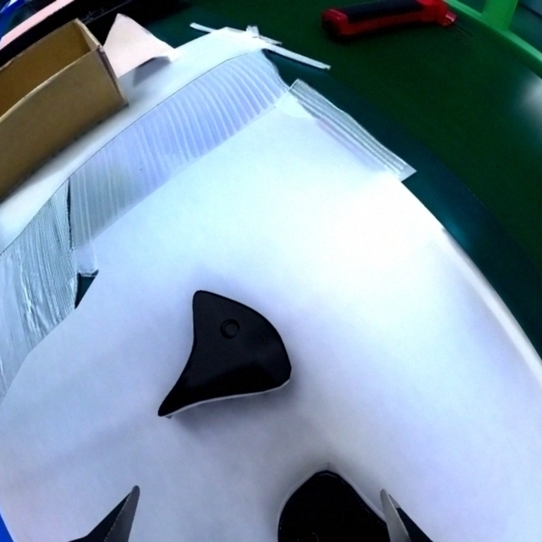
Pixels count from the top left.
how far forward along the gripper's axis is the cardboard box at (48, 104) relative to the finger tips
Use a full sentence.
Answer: Counting only the direction the gripper points, the cardboard box at (48, 104) is ahead of the jaw tips by 6.7 inches.
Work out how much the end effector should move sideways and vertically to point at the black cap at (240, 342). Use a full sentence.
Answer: The sideways and vertical offset from the gripper's axis to the black cap at (240, 342) is 0.4 inches to the left and 1.2 inches up.
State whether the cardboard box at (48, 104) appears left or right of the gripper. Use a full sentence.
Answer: Compared with the jaws, the cardboard box at (48, 104) is off to the left.
